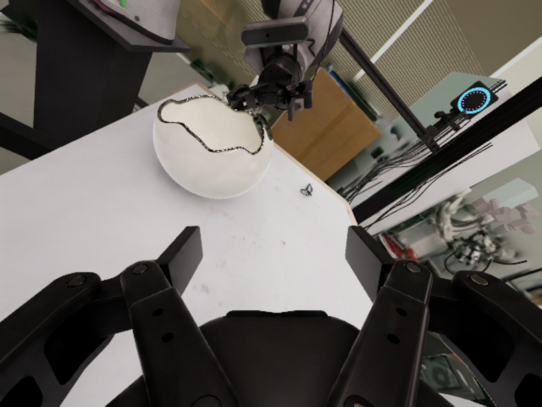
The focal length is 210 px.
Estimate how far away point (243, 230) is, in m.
0.27
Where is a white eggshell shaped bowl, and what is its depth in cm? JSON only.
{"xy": [215, 147], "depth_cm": 30.9}
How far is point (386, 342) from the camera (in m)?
0.04
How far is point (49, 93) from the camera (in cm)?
45.8
